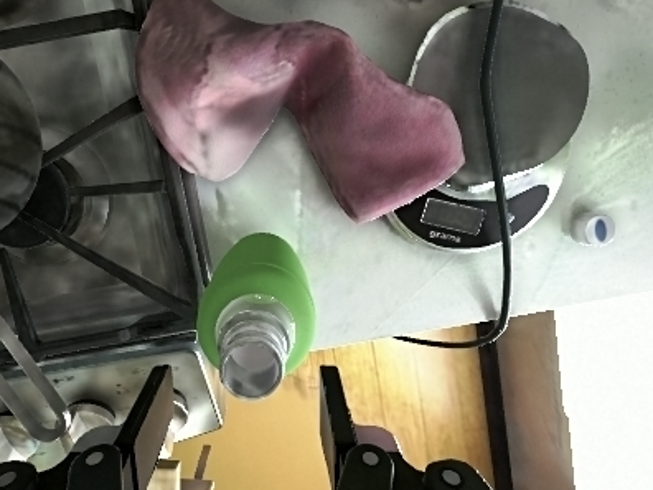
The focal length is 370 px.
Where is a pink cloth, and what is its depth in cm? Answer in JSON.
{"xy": [195, 99], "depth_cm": 26.7}
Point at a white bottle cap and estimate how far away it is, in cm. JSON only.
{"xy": [584, 223], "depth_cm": 33.7}
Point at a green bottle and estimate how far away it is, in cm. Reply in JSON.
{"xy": [239, 319], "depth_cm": 17.2}
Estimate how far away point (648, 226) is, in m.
0.353
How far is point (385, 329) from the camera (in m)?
0.360
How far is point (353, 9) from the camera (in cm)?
32.9
